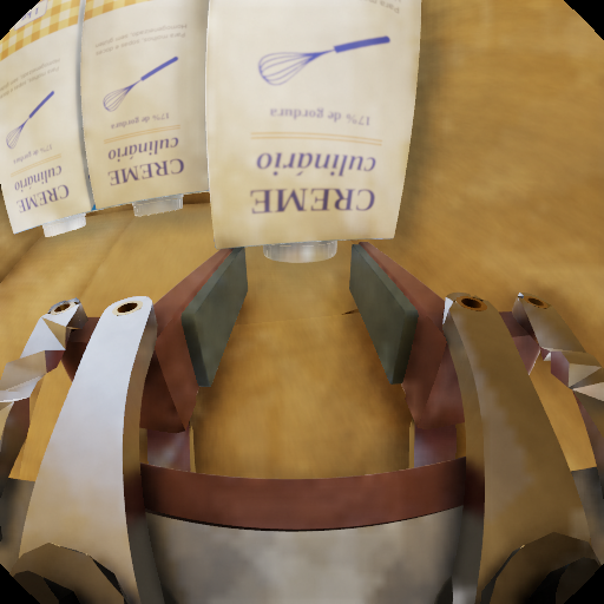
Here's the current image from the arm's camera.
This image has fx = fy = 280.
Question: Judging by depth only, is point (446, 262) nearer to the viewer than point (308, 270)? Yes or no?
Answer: yes

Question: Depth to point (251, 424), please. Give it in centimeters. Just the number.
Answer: 6.6

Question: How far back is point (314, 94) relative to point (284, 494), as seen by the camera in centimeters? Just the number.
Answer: 5.0

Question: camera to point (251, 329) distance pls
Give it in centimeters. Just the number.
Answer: 9.7

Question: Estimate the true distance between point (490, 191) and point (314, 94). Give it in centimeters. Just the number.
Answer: 6.5

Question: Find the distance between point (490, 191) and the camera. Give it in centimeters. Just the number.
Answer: 7.1

